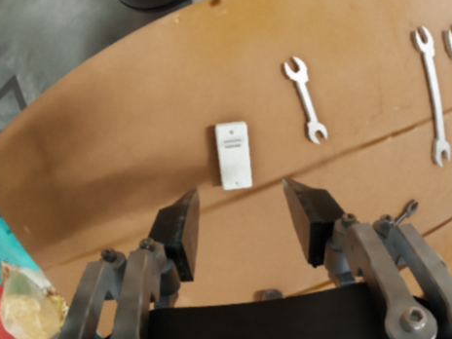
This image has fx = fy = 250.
What's the minimum gripper opening that fits around the small rectangular box @ [237, 162]?
Answer: Somewhere near 22 millimeters.
Straight-line distance, the small spanner @ [305, 96] to the yellowish plastic bag @ [20, 312]?
Answer: Straight line: 418 millimeters.
What's the as-the-crow-flies distance from the bright medium spanner @ [426, 48] to the small rectangular box @ [237, 162]?
Answer: Close to 196 millimeters.
Give me the longest visible dimension of the small rectangular box @ [237, 162].
Answer: around 48 millimeters
Of the two, the yellowish plastic bag @ [20, 312] and the small spanner @ [305, 96], which one is farther back?
Answer: The yellowish plastic bag is the farther one.
